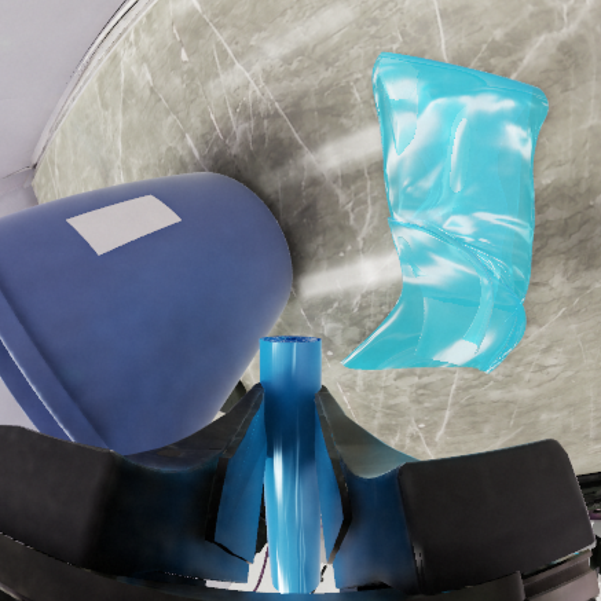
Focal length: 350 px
The blue trash bag at (483, 182) has a depth from the camera of twenty-two centimetres.
The distance from the camera to the surface at (372, 545) is four centimetres.
The surface at (319, 256) lies at roughly thirty-three centimetres from the camera.
The scene depth at the surface at (559, 168) is nineteen centimetres.
Measured from the camera, the surface at (323, 427) is nine centimetres away.
From the lens, the surface at (282, 92) is about twenty-six centimetres away.
Taking the surface at (39, 235) as the reference, the surface at (224, 211) is farther away by eleven centimetres.
The surface at (319, 256) and the blue trash bag at (483, 182) are sixteen centimetres apart.
